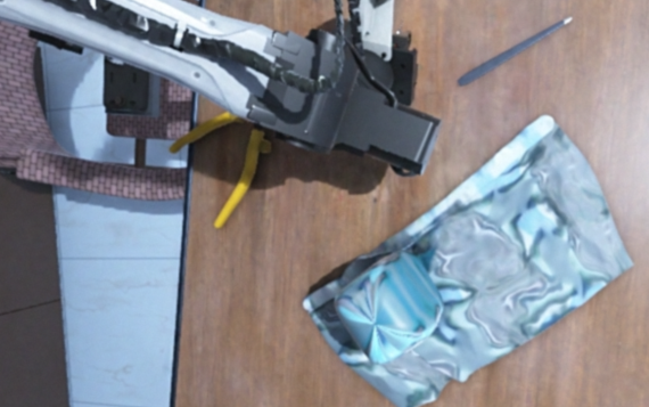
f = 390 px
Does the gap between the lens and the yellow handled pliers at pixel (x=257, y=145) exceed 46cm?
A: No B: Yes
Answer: B
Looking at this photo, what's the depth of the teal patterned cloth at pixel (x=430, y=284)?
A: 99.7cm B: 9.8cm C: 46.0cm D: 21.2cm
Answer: C
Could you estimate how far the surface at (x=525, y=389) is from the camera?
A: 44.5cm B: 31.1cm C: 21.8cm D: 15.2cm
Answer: A
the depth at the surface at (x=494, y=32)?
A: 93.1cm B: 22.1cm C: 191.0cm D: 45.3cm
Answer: D
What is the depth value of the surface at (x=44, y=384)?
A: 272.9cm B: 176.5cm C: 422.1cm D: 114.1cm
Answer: B
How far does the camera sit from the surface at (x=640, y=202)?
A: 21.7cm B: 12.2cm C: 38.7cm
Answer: C
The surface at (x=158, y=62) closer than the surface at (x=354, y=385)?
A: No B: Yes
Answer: B
